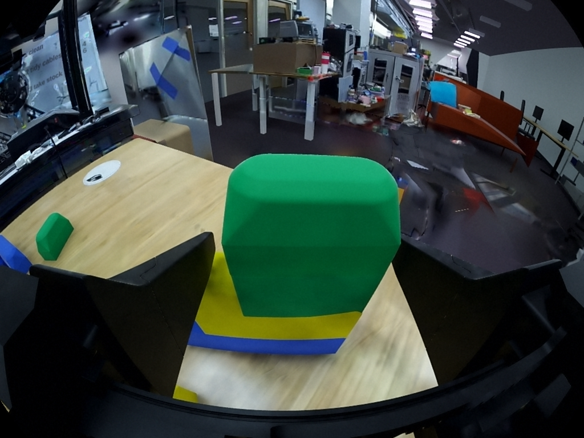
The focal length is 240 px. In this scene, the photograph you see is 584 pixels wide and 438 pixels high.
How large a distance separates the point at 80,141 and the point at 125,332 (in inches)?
26.94

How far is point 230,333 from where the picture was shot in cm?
13.6

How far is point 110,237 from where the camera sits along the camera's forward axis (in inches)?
9.69

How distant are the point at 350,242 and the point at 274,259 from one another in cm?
2.7

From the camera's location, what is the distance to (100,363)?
0.035 metres

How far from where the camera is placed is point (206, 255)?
0.096 meters

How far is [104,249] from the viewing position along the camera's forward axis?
0.757 feet

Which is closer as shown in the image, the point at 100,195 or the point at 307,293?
the point at 307,293

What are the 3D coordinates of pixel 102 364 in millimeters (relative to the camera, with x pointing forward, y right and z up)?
(35, -43, -33)

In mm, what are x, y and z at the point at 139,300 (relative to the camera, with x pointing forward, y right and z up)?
(52, -41, -22)

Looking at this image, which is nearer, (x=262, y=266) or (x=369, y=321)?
(x=262, y=266)

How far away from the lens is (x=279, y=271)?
8.7 cm

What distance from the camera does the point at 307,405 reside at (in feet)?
0.444

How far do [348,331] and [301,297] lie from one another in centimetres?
5.5

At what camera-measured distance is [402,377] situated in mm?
148

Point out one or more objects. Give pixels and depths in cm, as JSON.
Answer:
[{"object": "blue toy brick", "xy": [198, 335], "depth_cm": 14.3}, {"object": "green toy brick", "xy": [55, 231], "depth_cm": 21.0}, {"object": "white disc", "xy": [108, 169], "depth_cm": 37.6}]

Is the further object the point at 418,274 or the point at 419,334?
the point at 419,334

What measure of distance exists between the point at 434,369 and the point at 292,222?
80mm
